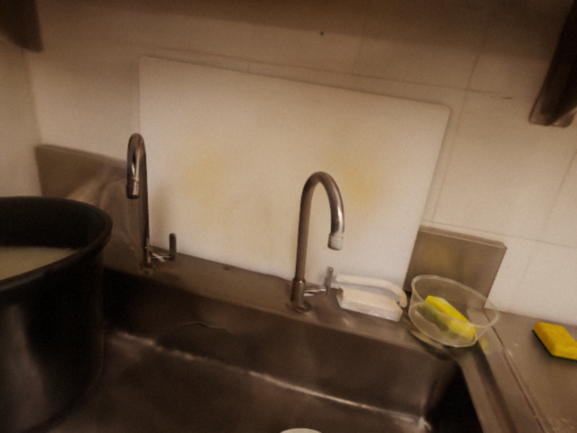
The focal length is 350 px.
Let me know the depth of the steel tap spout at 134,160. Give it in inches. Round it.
19
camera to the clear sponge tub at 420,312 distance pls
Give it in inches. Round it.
23
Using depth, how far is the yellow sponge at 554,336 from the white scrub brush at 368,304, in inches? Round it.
13
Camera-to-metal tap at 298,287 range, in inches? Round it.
25
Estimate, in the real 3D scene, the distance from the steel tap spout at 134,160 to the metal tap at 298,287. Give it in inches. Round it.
14
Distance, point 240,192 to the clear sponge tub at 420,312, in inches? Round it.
15
